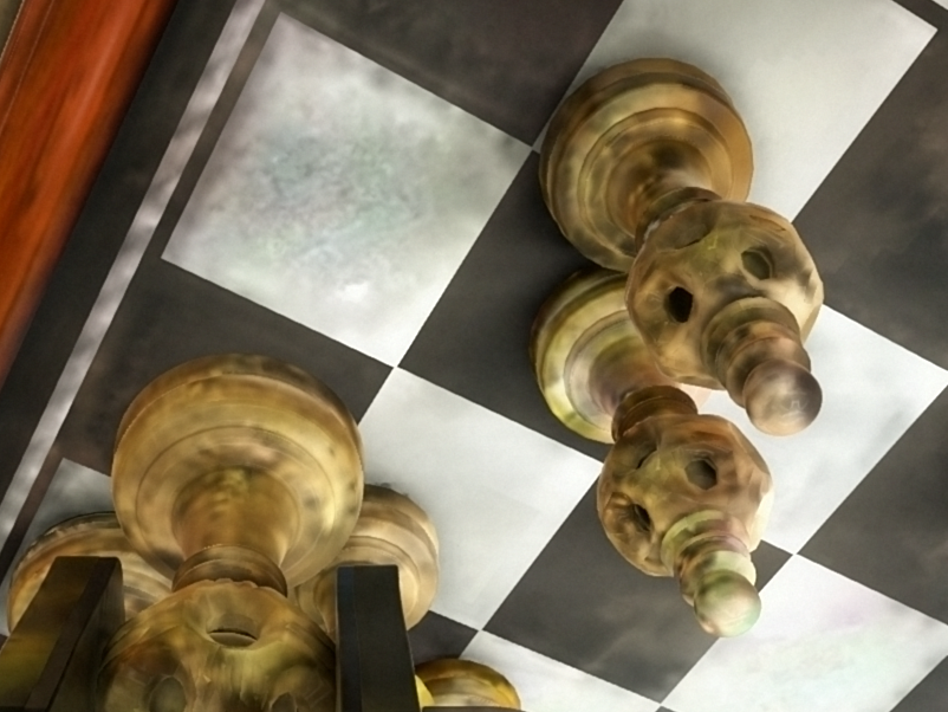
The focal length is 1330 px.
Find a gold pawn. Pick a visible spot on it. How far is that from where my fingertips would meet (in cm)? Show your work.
Where the fingertips would meet: pixel (231, 644), depth ≈ 14.2 cm
Gold pawn: pixel (660, 478), depth ≈ 16.1 cm
Ahead = object depth - fingertip depth = 16.1 - 14.2 = 1.9 cm
Right of the fingertips ≈ 5.0 cm
Down from the fingertips ≈ -1.8 cm
Total distance = √(ahead² + right² + down²) = √(1.9² + 5.0² + (-1.8)²) = 5.6 cm
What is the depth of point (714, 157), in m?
0.176
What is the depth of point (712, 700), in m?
0.248
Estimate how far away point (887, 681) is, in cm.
24.6
